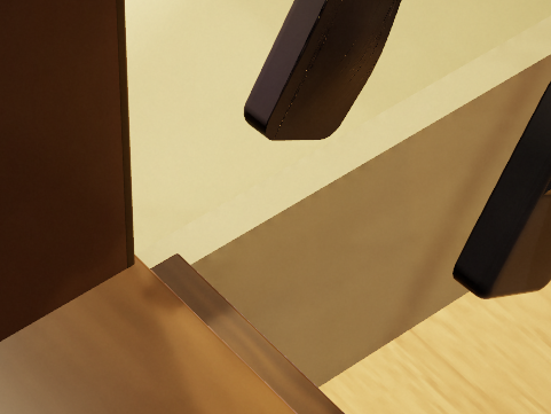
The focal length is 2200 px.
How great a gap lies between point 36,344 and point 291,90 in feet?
0.237

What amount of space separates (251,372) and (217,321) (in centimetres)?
2.7

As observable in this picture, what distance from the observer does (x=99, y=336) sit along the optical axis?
40.0 cm

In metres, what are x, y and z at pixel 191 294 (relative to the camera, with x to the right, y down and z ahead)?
(-0.016, 0.017, 0.424)

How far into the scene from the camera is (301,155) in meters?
0.606

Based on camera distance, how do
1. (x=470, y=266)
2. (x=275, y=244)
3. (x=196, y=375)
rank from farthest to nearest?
(x=275, y=244), (x=196, y=375), (x=470, y=266)

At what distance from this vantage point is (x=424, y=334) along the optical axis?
1.823 metres

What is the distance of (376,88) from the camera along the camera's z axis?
2.049ft

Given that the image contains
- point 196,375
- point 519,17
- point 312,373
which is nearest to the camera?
point 196,375

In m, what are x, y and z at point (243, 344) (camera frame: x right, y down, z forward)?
(-0.006, 0.026, 0.416)

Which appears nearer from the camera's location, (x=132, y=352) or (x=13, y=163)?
(x=13, y=163)

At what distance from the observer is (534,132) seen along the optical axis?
0.336m

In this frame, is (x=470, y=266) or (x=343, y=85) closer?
(x=470, y=266)

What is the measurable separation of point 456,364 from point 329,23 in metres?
1.456

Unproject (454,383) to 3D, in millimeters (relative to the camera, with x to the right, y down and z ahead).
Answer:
(145, 143, 1788)

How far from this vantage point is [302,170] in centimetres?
50.4

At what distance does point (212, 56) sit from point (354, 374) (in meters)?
1.176

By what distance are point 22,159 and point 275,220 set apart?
0.431 feet

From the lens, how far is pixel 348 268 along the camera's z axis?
0.530 metres

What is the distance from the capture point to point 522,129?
0.545 meters

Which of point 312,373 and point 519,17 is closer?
point 312,373

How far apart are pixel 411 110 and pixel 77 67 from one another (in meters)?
0.165

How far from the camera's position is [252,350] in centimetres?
41.5
